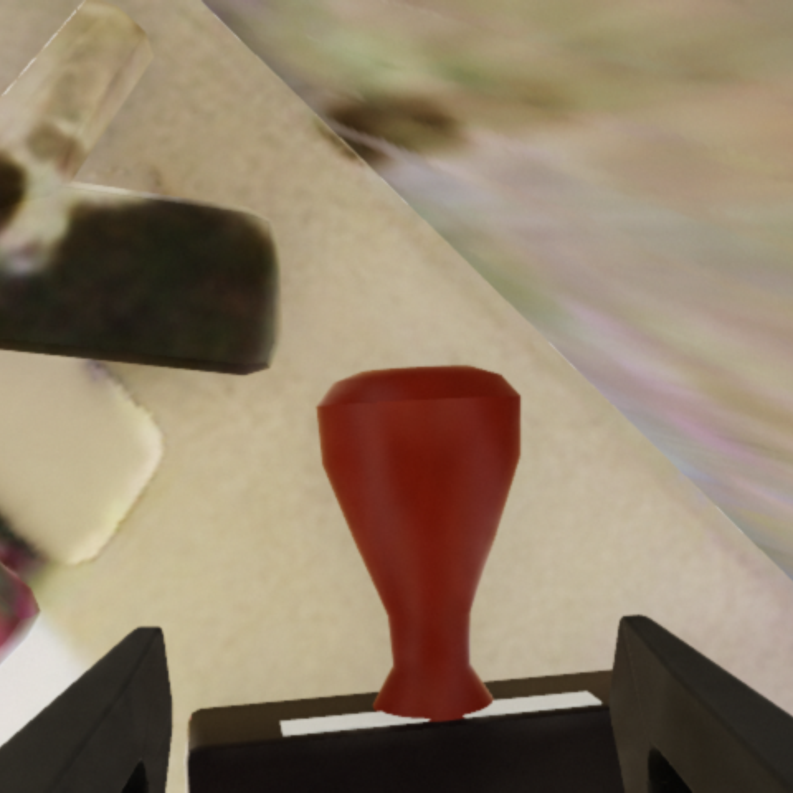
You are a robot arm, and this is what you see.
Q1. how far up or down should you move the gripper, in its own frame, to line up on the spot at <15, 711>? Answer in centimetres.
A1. down 3.6 cm

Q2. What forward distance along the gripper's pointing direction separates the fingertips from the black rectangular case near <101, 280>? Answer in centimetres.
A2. about 5.5 cm

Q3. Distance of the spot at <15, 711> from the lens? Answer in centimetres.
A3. about 15.7 cm

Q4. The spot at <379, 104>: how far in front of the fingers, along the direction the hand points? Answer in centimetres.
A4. about 6.5 cm

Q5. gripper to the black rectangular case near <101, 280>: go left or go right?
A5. left

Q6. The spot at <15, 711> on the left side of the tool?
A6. yep

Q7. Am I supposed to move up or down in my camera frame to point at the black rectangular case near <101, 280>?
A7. up

